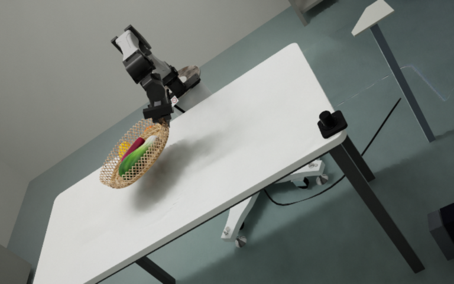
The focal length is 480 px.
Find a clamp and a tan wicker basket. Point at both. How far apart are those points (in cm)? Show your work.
Clamp: pixel (336, 120), depth ≈ 130.2 cm
Tan wicker basket: pixel (151, 131), depth ≈ 172.7 cm
Gap across the image ≈ 57.0 cm
Depth gap = 172.7 − 130.2 = 42.5 cm
Distance = √(gap across the image² + depth gap²) = √(57.0² + 42.5²) = 71.1 cm
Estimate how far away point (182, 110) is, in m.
2.061
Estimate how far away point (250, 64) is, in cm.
346.6
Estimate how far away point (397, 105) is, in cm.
233.5
